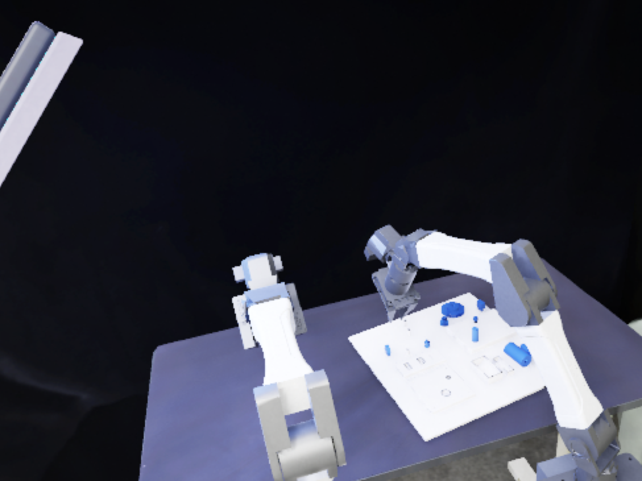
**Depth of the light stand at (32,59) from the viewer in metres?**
roughly 0.72 m

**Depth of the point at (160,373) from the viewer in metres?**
roughly 1.39 m

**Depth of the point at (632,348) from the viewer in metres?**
roughly 1.24 m

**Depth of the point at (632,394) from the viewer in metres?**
roughly 1.12 m

